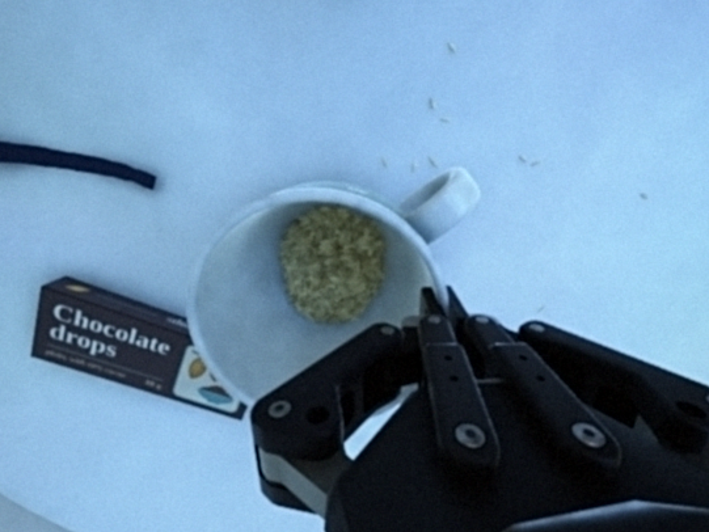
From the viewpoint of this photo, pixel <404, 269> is 0.21 meters away.
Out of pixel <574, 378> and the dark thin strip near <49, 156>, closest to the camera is pixel <574, 378>.
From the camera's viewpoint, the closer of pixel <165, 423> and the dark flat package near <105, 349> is the dark flat package near <105, 349>.
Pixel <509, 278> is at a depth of 0.24 meters.
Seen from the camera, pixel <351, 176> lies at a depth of 0.22 meters.
